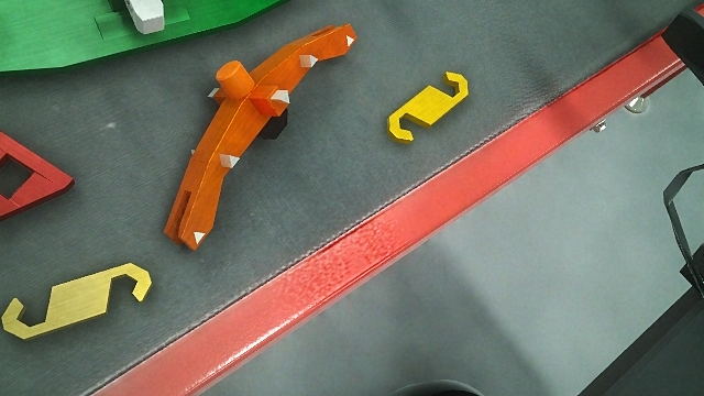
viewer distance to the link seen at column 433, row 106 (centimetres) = 45
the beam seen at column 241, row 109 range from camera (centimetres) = 38
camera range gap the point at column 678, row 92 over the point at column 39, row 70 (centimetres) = 123
